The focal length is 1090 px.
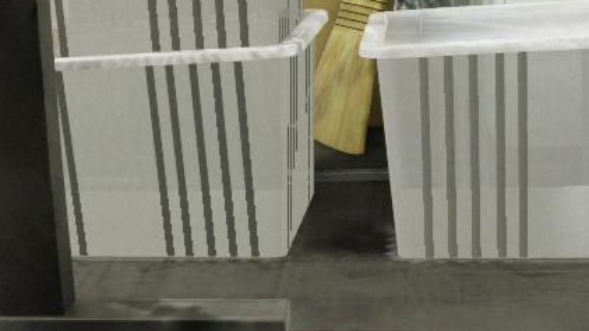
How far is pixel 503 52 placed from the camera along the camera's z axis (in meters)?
1.48

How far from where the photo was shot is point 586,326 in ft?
4.43

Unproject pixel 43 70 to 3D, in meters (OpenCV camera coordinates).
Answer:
(-0.274, -0.104, 1.181)

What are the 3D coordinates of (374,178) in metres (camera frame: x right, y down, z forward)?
(0.147, 0.023, 2.034)

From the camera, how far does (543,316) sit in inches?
54.49

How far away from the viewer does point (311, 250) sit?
166.4 cm

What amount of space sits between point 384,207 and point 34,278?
780 millimetres

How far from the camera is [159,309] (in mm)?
1251

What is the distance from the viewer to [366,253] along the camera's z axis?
1.64 meters

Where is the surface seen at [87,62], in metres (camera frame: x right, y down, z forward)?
(-0.298, -0.149, 1.556)

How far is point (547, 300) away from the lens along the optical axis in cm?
143.3

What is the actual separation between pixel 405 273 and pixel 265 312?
373 millimetres

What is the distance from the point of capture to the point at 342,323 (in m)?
1.39

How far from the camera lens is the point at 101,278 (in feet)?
5.19
